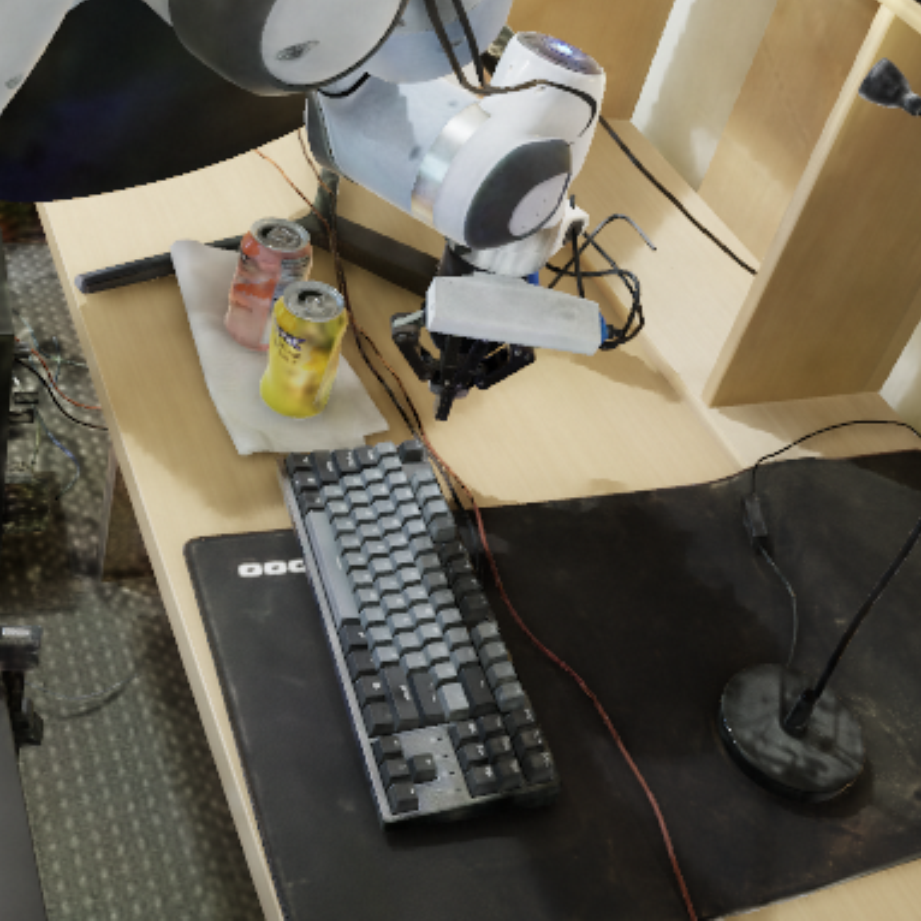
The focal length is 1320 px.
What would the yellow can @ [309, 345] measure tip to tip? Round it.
13 cm
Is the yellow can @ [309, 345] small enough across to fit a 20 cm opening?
yes
